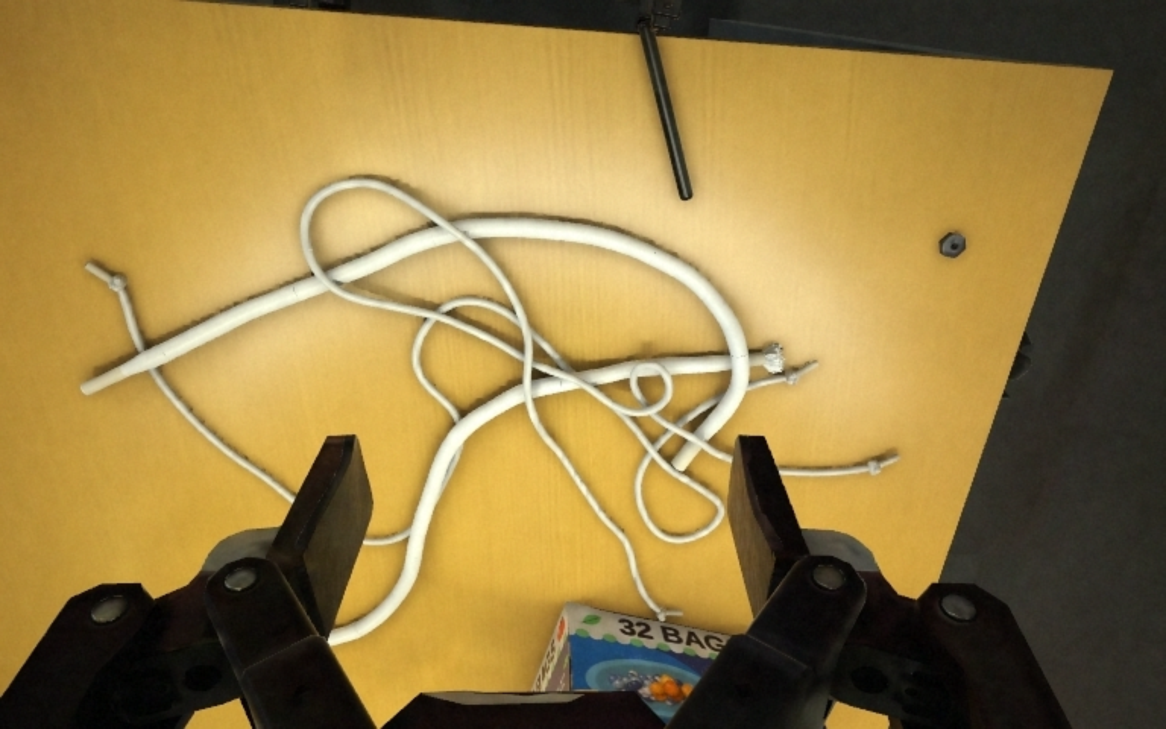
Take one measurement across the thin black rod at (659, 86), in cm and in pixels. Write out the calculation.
Actual size ≈ 12.3 cm
Endpoints: (644, 21), (688, 200)
Size in pixels = √((688 - 644)² + (200 - 21)²) = 184 px
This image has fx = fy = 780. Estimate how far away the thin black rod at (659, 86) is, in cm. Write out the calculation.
Depth = focal length · actual size / size in pixels = 780 · 12.3 / 184 = 52.1 cm
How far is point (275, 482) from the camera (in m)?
0.64
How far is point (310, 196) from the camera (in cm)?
54.7
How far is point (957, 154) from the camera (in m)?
0.57
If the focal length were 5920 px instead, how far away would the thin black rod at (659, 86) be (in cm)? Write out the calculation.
Depth = focal length · actual size / size in pixels = 5920 · 12.3 / 184 = 395.7 cm
